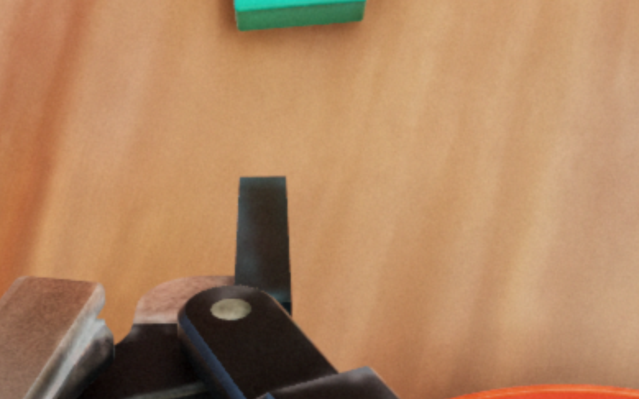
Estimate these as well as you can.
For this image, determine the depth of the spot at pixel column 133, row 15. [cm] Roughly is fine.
26 cm.
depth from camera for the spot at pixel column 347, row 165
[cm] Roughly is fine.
26 cm.
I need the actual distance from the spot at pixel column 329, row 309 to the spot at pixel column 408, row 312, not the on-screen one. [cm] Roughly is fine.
2 cm.
